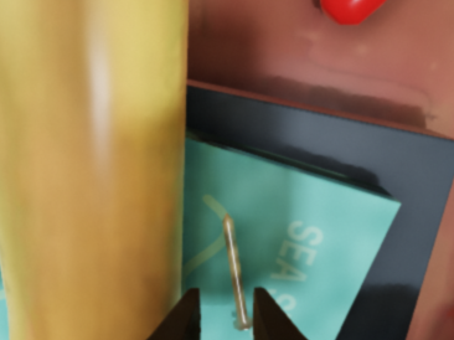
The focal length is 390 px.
Hey, is the hand aimed at the screw at 231,245 to within about 2 cm?
Answer: Yes
Hey, is the hand aimed at the spot at 334,159 to within about 2 cm?
Answer: No
Advance the TCP 4 cm along its approach direction: would it remain short of the screw at 231,245?
Answer: No
remaining end effector advance to the spot at 334,159 (cm)?
Answer: Approximately 4.7 cm
